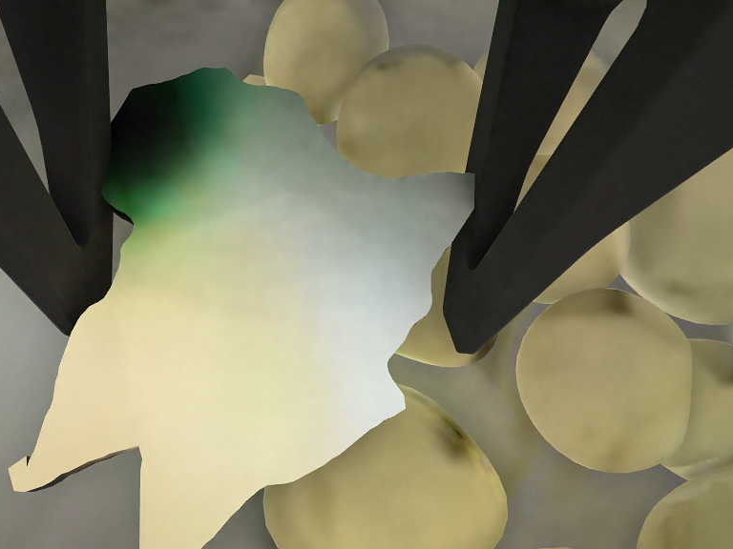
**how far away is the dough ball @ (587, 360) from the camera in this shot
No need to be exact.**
The dough ball @ (587, 360) lies at roughly 11 cm from the camera.

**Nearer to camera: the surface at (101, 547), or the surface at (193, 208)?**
In the comparison between the surface at (101, 547) and the surface at (193, 208), the closer to the camera is the surface at (193, 208).

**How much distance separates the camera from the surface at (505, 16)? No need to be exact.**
Seen from the camera, the surface at (505, 16) lies at a depth of 9 cm.

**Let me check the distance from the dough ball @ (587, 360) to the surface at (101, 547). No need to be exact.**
Measured point to point, the dough ball @ (587, 360) and the surface at (101, 547) are 12 cm apart.

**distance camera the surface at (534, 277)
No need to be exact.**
Looking through the camera, the surface at (534, 277) is about 7 cm away.

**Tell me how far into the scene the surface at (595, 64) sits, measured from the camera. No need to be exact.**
The surface at (595, 64) appears at a camera distance of 15 cm.

